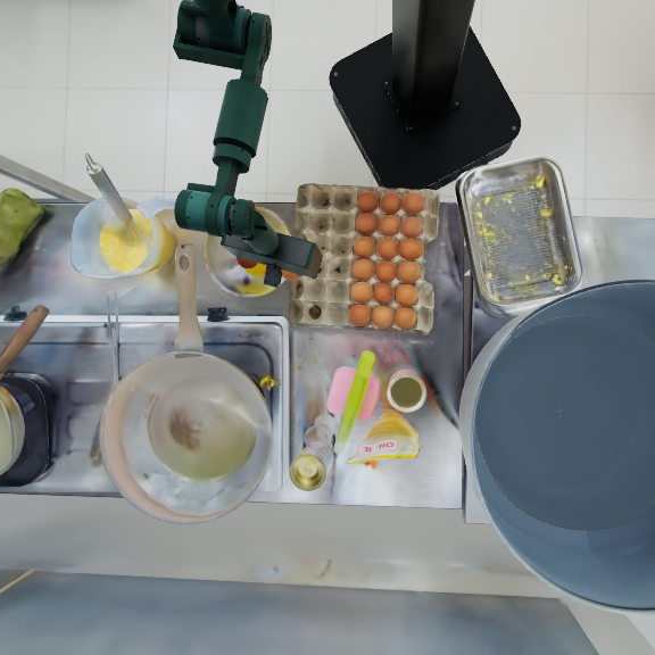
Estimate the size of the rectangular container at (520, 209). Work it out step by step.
Actual size ~ 29.3 cm
Opposite edges: (507, 160), (536, 301)
Size in the image = sqrt((536 - 507)**2 + (301 - 160)**2) = 144 px
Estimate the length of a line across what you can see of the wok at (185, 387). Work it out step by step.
Actual size ~ 25.9 cm
Opposite edges: (98, 427), (235, 365)
Size in the image = sqrt((235 - 98)**2 + (427 - 365)**2) = 150 px
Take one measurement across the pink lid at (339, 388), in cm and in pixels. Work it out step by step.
Actual size ~ 9.6 cm
Opposite edges: (332, 412), (347, 367)
Size in the image = sqrt((347 - 332)**2 + (412 - 367)**2) = 47 px
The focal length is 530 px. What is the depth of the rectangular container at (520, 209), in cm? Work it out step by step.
Depth = focal length * actual size / size in the image = 530 * 29.3 / 144 = 107.8 cm
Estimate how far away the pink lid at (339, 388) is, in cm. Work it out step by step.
Depth = focal length * actual size / size in the image = 530 * 9.6 / 47 = 108.3 cm
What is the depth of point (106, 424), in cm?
94.7
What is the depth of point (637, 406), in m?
1.108
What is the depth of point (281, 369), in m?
1.054
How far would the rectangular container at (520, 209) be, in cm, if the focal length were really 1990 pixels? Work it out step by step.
Depth = focal length * actual size / size in the image = 1990 * 29.3 / 144 = 404.9 cm
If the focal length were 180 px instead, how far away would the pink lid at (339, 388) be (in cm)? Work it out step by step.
Depth = focal length * actual size / size in the image = 180 * 9.6 / 47 = 36.8 cm
